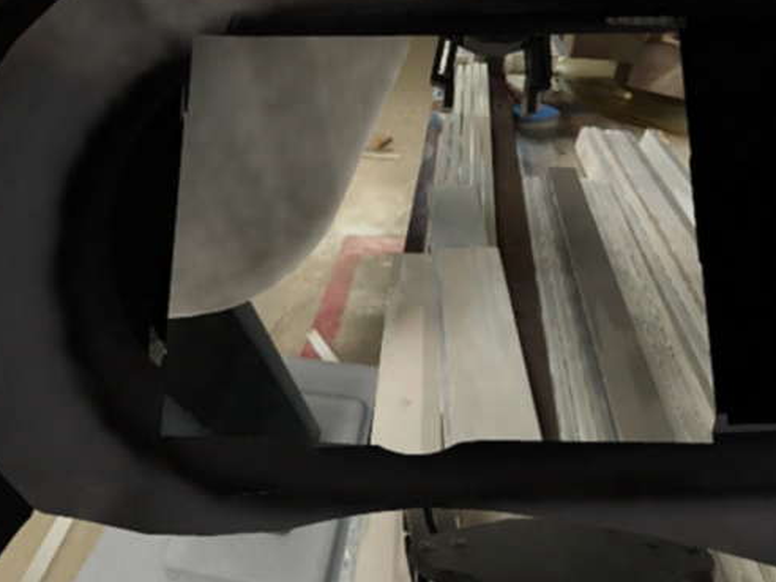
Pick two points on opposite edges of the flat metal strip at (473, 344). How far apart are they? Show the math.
Real size ~ 4.8 cm
Opposite edges: (444, 347), (518, 341)
Apparent size = sqrt((518 - 444)**2 + (347 - 341)**2) = 74 px
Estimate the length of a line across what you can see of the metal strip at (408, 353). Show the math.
Real size ~ 3.7 cm
Opposite edges: (382, 353), (438, 353)
Apparent size = 438 - 382 = 56 px
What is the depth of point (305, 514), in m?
0.015
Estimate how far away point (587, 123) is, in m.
0.538
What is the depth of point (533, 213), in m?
0.354
